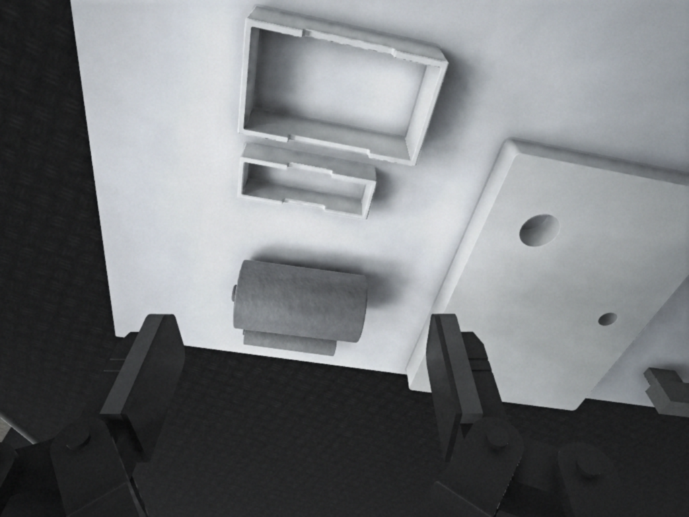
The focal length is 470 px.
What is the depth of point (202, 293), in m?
0.24
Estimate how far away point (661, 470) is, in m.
0.36
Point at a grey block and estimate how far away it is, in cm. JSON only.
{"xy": [671, 396], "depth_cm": 26.1}
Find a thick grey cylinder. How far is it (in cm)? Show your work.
Location: (333, 316)
Endpoints: (232, 292), (366, 309)
Size in pixels = √((366 - 232)² + (309 - 292)²) = 135 px
Real size ≈ 6.0 cm
Distance from the camera = focal length · real size / size in pixels = 470 · 6.0 / 135 = 20.9 cm
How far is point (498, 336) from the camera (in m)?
0.24
